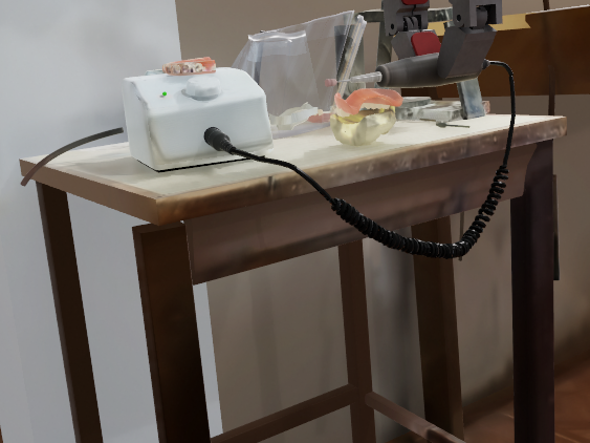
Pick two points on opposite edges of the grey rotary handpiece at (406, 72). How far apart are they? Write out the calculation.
Real size: about 2.6 cm
Endpoints: (405, 59), (408, 87)
Apparent size = sqrt((408 - 405)^2 + (87 - 59)^2) = 28 px
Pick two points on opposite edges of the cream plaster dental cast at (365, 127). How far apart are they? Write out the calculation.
Real size: about 6.1 cm
Endpoints: (332, 132), (395, 123)
Apparent size = sqrt((395 - 332)^2 + (132 - 123)^2) = 64 px
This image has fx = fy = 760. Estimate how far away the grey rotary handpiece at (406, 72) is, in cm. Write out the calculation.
Distance from the camera = focal length * real size / apparent size = 760 * 2.6 / 28 = 70.6 cm
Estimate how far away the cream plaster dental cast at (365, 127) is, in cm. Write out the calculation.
Distance from the camera = focal length * real size / apparent size = 760 * 6.1 / 64 = 72.4 cm
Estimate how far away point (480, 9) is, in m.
0.654
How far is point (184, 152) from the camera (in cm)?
67.7
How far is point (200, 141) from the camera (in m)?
0.683
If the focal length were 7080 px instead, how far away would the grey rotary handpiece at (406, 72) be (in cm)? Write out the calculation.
Distance from the camera = focal length * real size / apparent size = 7080 * 2.6 / 28 = 657.4 cm
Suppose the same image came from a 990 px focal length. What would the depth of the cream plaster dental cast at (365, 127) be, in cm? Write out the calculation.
Distance from the camera = focal length * real size / apparent size = 990 * 6.1 / 64 = 94.4 cm
